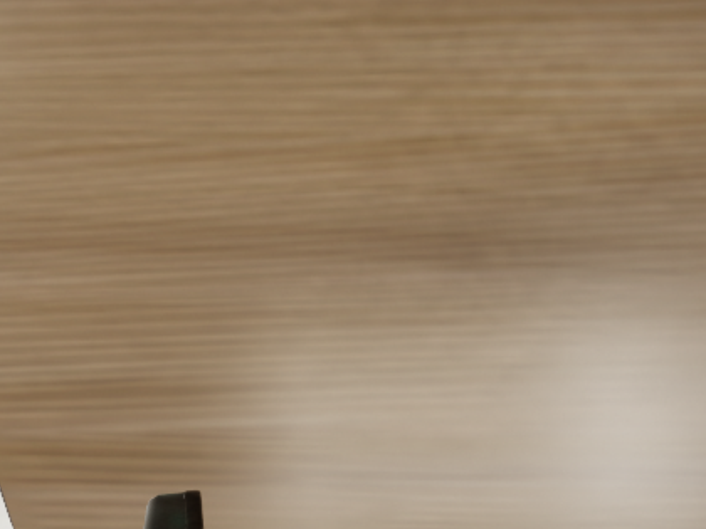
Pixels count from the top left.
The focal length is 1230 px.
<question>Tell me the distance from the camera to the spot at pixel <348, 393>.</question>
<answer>35.2 cm.</answer>
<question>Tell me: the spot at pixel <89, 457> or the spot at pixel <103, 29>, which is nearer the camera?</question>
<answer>The spot at pixel <103, 29>.</answer>
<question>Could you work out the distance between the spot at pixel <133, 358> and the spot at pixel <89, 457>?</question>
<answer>4.4 cm.</answer>
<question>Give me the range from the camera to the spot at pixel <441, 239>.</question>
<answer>32.1 cm.</answer>
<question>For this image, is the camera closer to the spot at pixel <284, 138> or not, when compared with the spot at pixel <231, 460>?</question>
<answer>Yes.</answer>
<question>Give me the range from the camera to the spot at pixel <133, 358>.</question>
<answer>35.2 cm.</answer>
